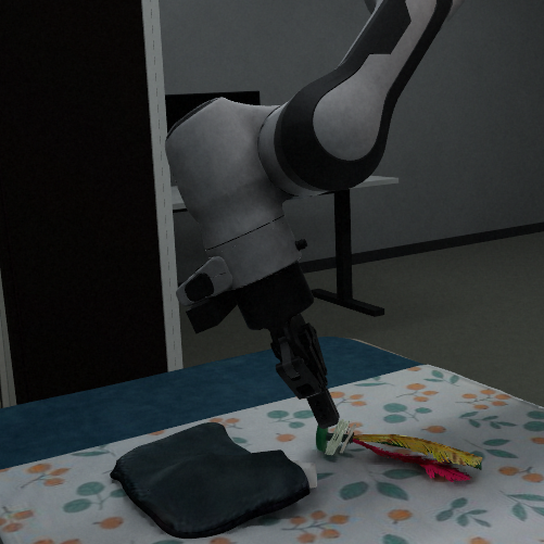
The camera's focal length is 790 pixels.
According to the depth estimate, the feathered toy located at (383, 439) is 911 millimetres from the camera.
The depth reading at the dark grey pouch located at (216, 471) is 815 millimetres.
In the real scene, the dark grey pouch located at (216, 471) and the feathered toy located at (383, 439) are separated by 212 millimetres, point to point.
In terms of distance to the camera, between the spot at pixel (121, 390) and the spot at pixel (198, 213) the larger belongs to the spot at pixel (121, 390).
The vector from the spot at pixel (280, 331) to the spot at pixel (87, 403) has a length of 482 millimetres.
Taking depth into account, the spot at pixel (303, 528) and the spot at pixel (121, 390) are 499 millimetres apart.
